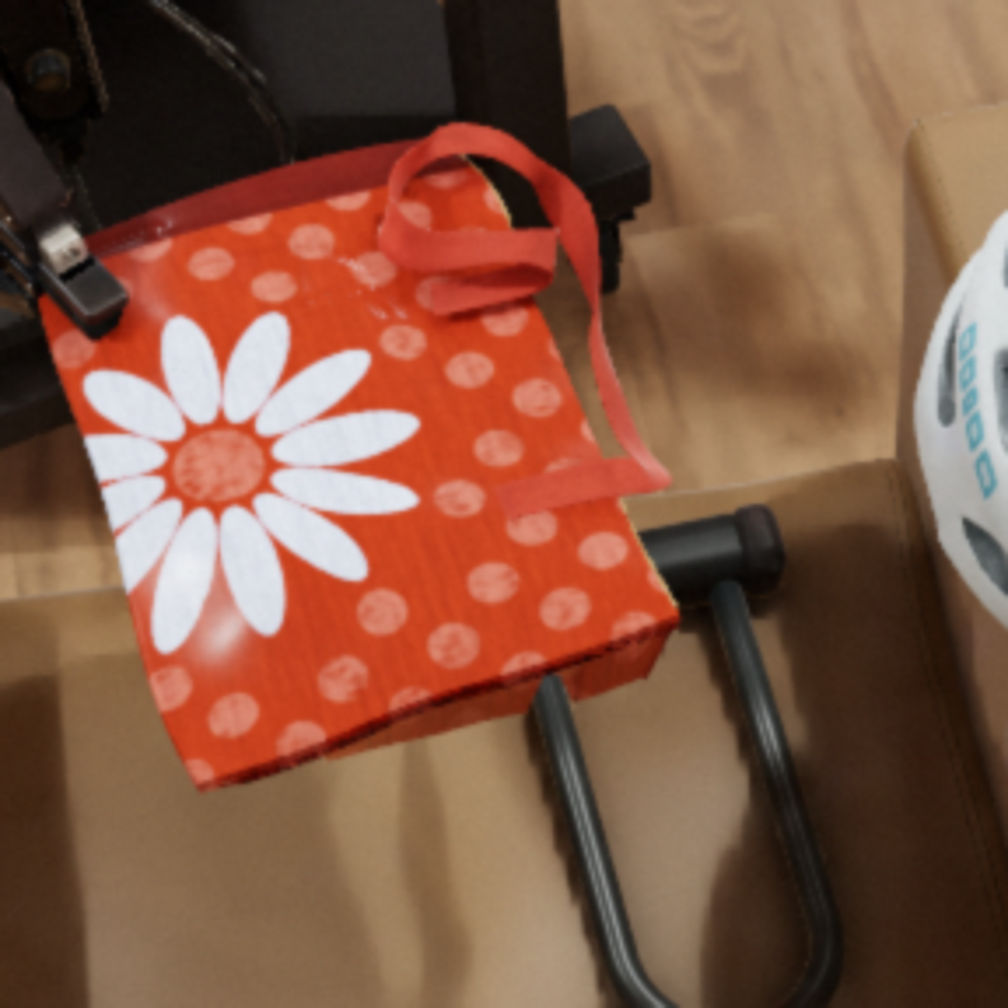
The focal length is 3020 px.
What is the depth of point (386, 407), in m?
1.246
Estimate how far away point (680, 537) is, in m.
1.498
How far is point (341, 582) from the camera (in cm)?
118.6
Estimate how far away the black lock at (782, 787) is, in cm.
153.2
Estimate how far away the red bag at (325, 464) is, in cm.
128.9
